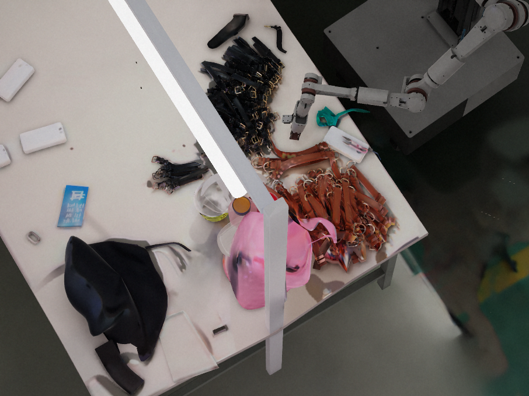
Prompt: Not the length, the width: how wide is the white paper at (178, 349) in centimeters? Round it. Leave out the unit.
Response: 13

Prompt: What would a ruler say the white paper at (178, 349) is, lengthwise in centimeters? Round it. Leave out the unit.
Response: 22

Prompt: So how far is the black cloth bag at (114, 287) from the white paper at (178, 349) in centimeters? Round it. Leave out the unit.
Response: 30

